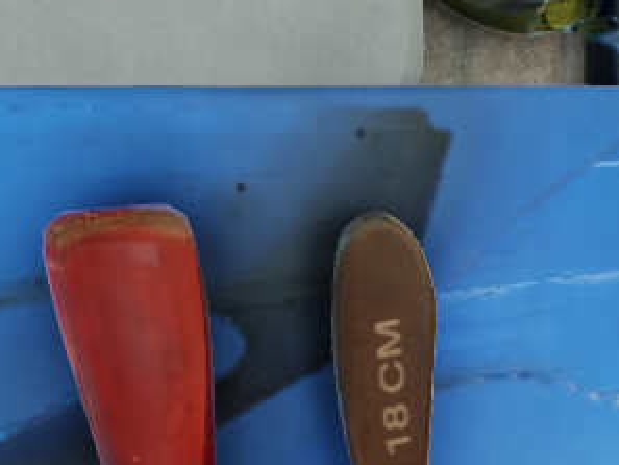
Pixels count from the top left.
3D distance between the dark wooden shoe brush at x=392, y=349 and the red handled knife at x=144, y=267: 2.3 inches
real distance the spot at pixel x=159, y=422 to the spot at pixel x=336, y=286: 2.0 inches
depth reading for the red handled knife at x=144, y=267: 4.8 inches
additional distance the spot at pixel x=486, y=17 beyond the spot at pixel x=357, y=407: 20.0 inches
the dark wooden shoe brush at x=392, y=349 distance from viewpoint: 5.3 inches
